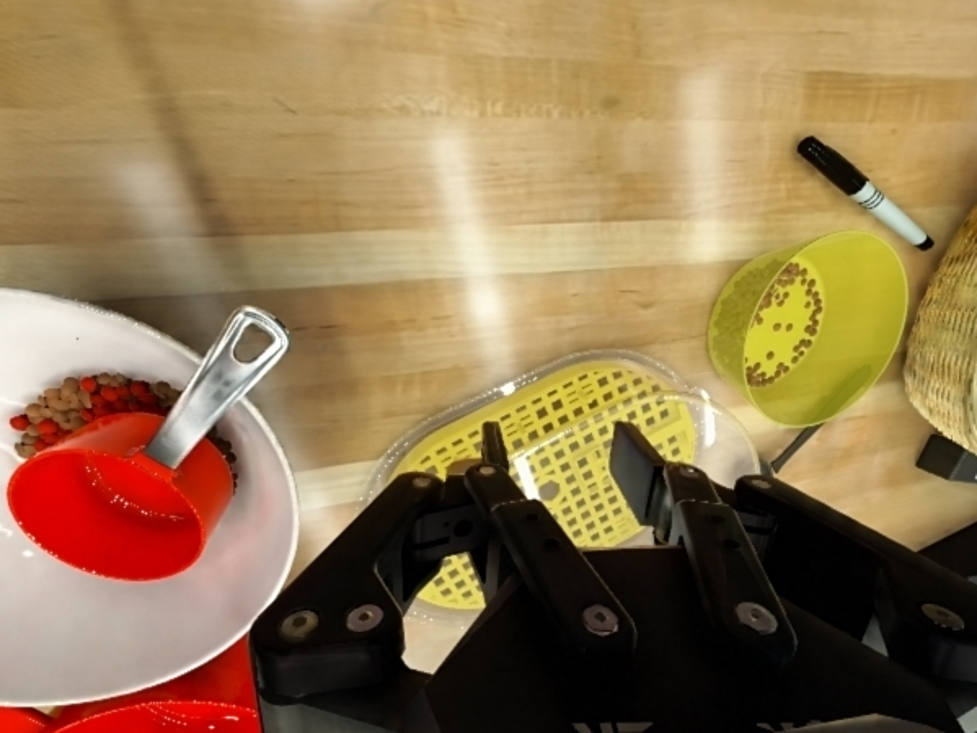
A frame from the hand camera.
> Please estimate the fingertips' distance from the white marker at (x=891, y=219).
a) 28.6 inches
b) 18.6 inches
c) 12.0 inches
c) 12.0 inches
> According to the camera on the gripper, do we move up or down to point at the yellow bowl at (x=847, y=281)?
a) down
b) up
b) up
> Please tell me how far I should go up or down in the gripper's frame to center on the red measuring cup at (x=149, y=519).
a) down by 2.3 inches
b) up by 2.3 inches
a) down by 2.3 inches
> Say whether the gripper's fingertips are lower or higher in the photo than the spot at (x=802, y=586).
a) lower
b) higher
b) higher
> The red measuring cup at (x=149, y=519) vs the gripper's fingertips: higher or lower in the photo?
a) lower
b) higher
a) lower
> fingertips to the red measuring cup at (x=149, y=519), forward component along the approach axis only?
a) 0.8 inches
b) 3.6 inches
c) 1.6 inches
c) 1.6 inches
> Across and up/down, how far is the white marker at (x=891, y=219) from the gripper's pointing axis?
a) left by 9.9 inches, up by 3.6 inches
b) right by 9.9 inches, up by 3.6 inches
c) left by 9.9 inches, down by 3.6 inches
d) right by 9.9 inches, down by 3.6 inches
b) right by 9.9 inches, up by 3.6 inches
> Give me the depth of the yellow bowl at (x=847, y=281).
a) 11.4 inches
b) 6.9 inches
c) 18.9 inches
a) 11.4 inches
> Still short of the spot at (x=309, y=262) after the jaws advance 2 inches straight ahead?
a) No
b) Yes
b) Yes
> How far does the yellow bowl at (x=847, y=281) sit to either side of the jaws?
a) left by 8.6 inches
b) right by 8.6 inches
b) right by 8.6 inches
